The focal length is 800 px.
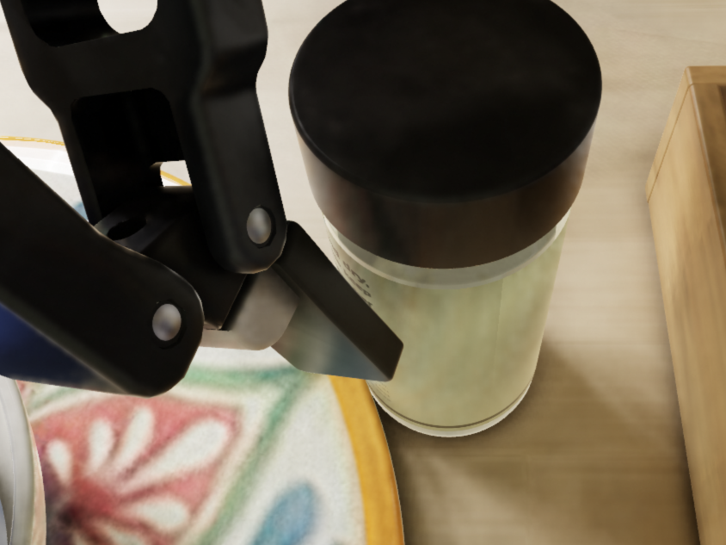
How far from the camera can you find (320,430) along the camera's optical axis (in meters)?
0.195

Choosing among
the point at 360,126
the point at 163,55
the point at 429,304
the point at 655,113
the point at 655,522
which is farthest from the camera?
the point at 655,113

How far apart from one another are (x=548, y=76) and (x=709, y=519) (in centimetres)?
11.6

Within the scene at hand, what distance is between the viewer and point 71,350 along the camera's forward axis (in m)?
0.084

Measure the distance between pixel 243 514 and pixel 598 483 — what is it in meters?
0.087

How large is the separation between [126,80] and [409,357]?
0.085 m

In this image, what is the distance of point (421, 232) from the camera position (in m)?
0.119

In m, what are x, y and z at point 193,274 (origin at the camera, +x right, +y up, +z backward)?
(-0.021, 0.000, -0.103)

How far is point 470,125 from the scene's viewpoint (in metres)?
0.117

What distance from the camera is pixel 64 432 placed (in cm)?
21.4

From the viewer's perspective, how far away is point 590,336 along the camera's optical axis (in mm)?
218

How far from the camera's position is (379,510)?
0.183 m

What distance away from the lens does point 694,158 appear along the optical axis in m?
0.189

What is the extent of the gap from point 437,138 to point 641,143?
0.155 m

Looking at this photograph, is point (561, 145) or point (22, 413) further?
point (22, 413)

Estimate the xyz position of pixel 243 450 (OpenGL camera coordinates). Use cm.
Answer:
(-2.9, -4.3, -19.8)

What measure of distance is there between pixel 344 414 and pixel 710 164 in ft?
0.342

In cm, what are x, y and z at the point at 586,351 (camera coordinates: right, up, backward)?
(6.1, -2.2, -21.6)

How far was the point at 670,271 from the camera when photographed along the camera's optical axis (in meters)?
0.211

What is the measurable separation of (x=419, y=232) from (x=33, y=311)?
5.7 centimetres

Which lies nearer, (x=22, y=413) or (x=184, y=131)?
(x=184, y=131)

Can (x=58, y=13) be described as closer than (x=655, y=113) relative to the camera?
Yes

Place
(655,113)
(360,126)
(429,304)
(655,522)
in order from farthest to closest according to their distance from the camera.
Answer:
(655,113) → (655,522) → (429,304) → (360,126)
